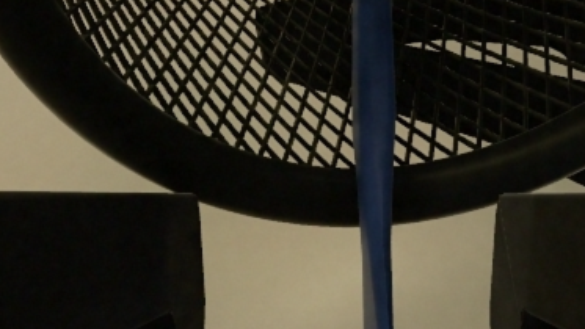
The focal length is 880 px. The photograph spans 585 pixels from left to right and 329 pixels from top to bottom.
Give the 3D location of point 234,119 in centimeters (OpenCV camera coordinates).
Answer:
(-1.8, -1.4, 26.9)

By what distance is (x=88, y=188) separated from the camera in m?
0.26

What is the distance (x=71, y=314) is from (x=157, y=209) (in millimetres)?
18

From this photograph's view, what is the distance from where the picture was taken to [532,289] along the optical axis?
6.8 centimetres

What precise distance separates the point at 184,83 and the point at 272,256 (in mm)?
145

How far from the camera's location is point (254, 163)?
9.0 cm

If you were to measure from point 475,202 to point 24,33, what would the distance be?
5.2cm

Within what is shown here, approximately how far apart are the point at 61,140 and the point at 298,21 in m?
0.15

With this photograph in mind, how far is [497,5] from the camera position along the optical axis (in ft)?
0.47

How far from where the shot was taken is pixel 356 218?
0.310ft

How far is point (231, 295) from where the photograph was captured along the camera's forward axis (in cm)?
23.4

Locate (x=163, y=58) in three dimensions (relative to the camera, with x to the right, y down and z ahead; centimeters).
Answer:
(-1.5, -1.2, 10.1)

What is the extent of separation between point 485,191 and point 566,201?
3.8cm

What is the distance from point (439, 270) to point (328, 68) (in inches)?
5.12

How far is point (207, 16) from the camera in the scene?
0.968 feet

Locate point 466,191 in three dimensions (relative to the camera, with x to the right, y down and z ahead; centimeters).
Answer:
(1.9, 0.3, 9.7)

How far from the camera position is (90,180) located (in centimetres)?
25.8

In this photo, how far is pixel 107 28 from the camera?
9.5cm
